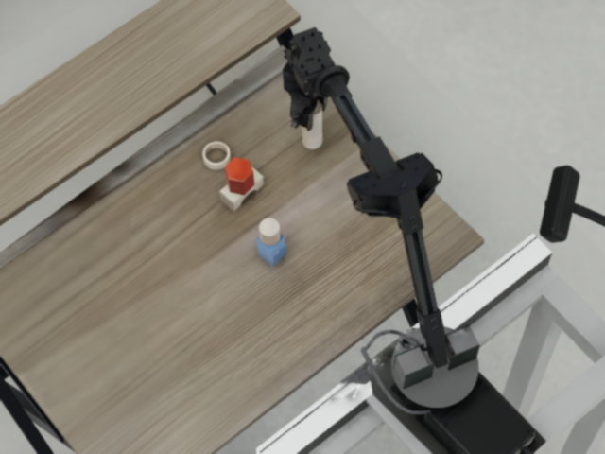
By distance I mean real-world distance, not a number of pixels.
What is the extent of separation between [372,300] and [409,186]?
0.35 m

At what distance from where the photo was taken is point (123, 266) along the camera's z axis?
6.735 ft

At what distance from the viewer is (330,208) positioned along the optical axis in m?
2.10

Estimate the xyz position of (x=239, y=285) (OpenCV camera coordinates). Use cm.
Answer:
(-8.9, 8.2, 204.0)

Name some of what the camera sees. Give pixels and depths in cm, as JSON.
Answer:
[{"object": "short cylinder", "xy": [267, 230], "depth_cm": 198.6}, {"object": "blue cube", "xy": [272, 253], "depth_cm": 201.6}, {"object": "red hexagonal block", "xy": [244, 171], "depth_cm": 204.6}, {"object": "white arch block", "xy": [235, 199], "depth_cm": 207.1}]

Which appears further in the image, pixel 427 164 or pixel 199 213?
pixel 199 213

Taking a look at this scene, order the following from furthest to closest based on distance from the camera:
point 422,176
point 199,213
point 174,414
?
point 199,213 > point 174,414 > point 422,176

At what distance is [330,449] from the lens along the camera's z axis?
1.98 meters

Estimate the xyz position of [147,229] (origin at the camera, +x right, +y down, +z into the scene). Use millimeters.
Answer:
(-223, 3, 2080)

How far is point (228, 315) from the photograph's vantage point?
6.623 feet

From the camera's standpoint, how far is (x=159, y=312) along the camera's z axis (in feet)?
6.63

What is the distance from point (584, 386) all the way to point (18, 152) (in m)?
0.84

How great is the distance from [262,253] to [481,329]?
331mm

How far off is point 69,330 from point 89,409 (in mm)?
120

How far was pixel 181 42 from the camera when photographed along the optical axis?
81.69 inches

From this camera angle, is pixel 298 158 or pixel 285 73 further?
pixel 298 158

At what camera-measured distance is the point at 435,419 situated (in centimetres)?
190.8

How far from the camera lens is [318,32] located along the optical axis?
6.228ft
